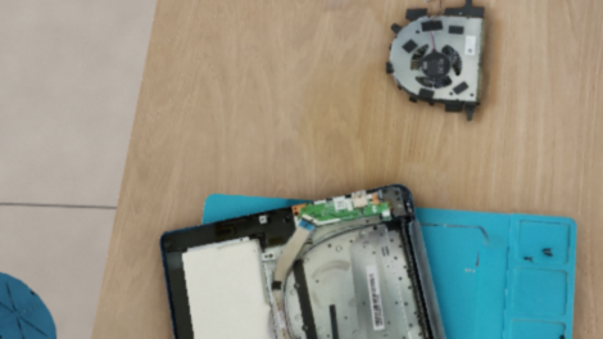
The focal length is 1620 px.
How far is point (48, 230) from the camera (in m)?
2.318
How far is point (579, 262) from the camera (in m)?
1.492
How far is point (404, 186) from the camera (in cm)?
150.4
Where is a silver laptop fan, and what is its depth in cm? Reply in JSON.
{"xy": [433, 60], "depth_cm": 157.3}
